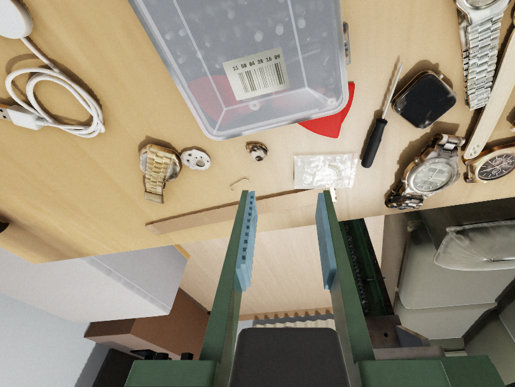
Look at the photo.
1. Which is the shorter reach from the fingertips, the black handled small screwdriver at (370, 147) or the white charger cable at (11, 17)? Return JSON.
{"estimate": "black handled small screwdriver"}
2. How far is the small clear zip bag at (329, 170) laterally from where the fingertips are? Give it in centimetres. Return JSON. Count right as positive.
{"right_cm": 4.3}
3. Forward gap along the gripper's axis between gripper tips and the surface at (308, 207)? Give it in centimetres. Return JSON.
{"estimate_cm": 8.0}
4. Is the surface at (308, 207) within 4 cm of the gripper's line of approach? Return JSON.
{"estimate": false}
